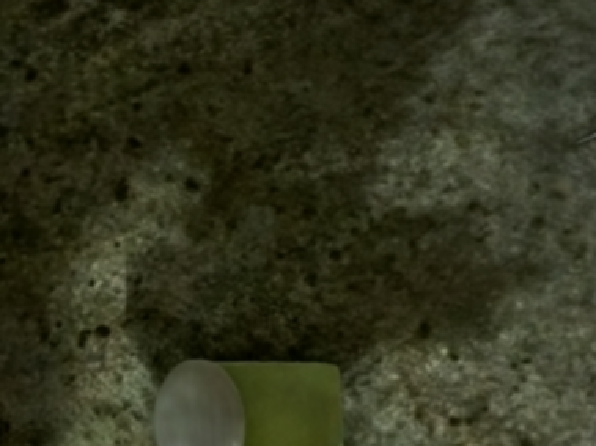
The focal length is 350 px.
Is the spot at pixel 257,325 nearer to the camera than the spot at pixel 191,432, or the other way round?

Pretty sure it's the spot at pixel 191,432.

Please compare the spot at pixel 426,292 and the spot at pixel 378,415 and say which is nearer to the camera.

I'd say the spot at pixel 378,415.

How far into the scene is the spot at pixel 318,41, counting from the camera? A rough figure will do.

Depth: 24 centimeters.

Find the depth of the spot at pixel 544,365. A rough figure will do.

Depth: 21 centimeters.

Camera distance of the spot at pixel 137,118? A rough figure will do.

19 centimeters.

Between the spot at pixel 137,118 and the spot at pixel 191,432, what's the distance? A rough figure will do.

Estimated: 16 centimeters.

